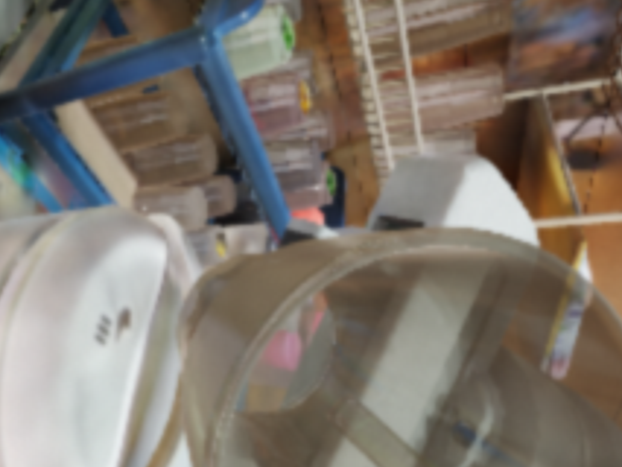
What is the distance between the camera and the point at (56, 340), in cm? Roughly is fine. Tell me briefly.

The estimated depth of the point at (56, 340) from the camera is 25 centimetres.

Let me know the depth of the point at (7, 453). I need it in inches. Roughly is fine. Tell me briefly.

In camera coordinates, the point at (7, 453) has a depth of 9 inches.

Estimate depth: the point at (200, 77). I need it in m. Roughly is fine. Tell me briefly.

The point at (200, 77) appears at a camera distance of 0.42 metres.

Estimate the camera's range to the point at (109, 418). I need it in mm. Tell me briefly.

The distance from the camera to the point at (109, 418) is 277 millimetres.

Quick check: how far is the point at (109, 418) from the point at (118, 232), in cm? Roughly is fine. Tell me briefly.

Between the point at (109, 418) and the point at (118, 232), the distance is 12 centimetres.

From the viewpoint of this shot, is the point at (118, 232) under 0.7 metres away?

Yes

